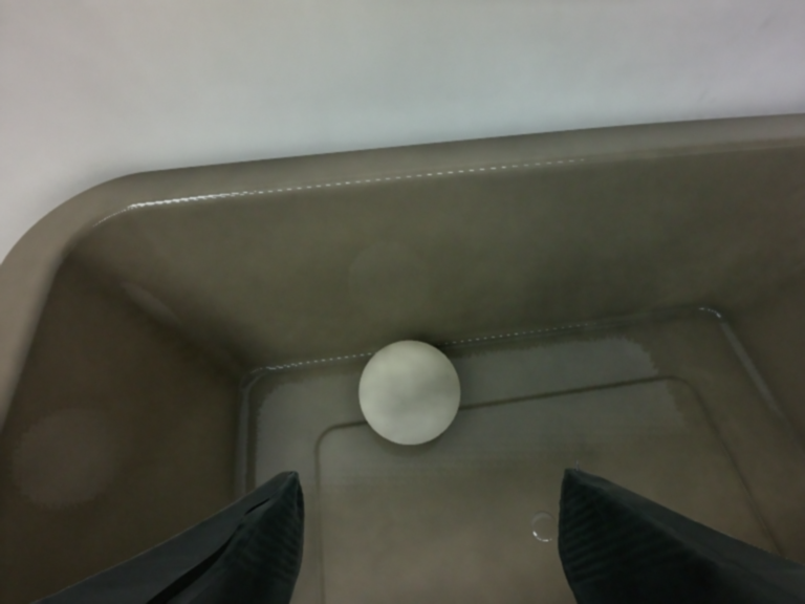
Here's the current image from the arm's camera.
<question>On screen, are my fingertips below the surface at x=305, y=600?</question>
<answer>no</answer>
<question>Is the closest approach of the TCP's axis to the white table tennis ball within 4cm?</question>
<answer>yes</answer>
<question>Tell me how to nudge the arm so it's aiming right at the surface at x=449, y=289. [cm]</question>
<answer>1.2cm right and 4.8cm up</answer>
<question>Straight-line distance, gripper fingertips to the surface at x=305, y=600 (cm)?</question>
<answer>8.9cm</answer>
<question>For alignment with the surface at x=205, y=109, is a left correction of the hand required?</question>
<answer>yes</answer>
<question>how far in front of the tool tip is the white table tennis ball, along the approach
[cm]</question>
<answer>4.8cm</answer>
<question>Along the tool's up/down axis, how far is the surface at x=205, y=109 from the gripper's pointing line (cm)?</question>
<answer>9.8cm up</answer>
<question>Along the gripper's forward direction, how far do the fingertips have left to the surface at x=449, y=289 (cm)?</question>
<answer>7.3cm</answer>
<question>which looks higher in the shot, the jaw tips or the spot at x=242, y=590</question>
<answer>the jaw tips</answer>
